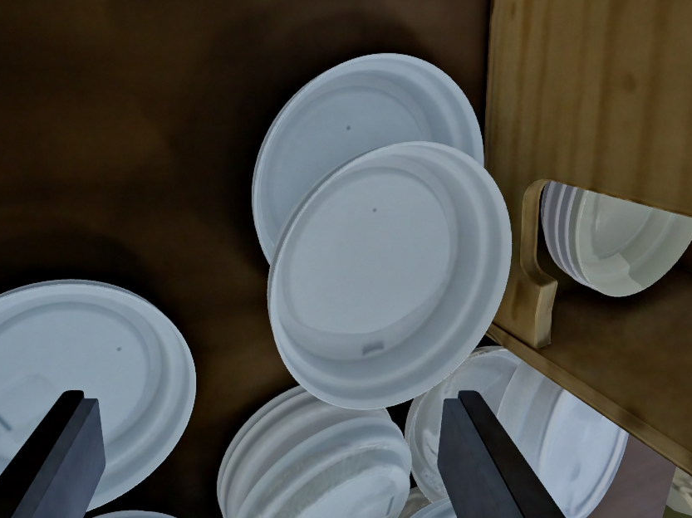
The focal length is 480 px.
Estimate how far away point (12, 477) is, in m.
0.078
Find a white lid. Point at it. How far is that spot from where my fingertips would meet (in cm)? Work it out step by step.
Where the fingertips would meet: pixel (271, 431), depth ≈ 10.1 cm
White lid: pixel (412, 294), depth ≈ 17.6 cm
Forward = object depth - fingertip depth = 17.6 - 10.1 = 7.5 cm
Right of the fingertips ≈ 5.0 cm
Down from the fingertips ≈ -1.4 cm
Straight-line distance = √(forward² + right² + down²) = √(7.5² + 5.0² + (-1.4)²) = 9.1 cm
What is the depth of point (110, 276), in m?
0.157
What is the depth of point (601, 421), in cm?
22.2
